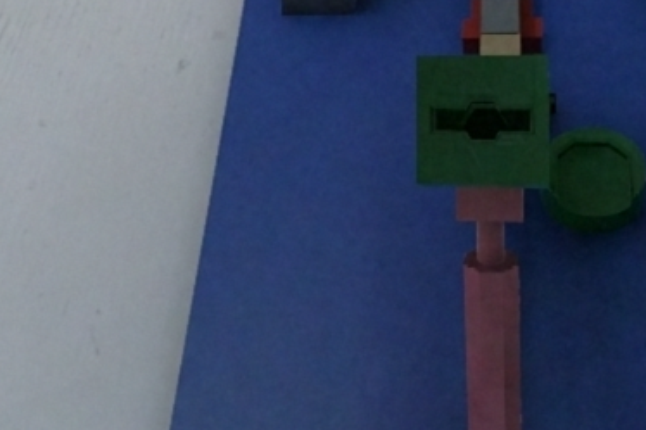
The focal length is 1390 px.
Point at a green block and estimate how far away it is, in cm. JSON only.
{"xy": [501, 92], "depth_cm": 25.7}
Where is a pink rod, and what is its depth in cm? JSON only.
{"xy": [484, 261], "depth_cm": 31.2}
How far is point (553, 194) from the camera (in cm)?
41.2
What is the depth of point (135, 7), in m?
0.533
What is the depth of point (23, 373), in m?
0.433
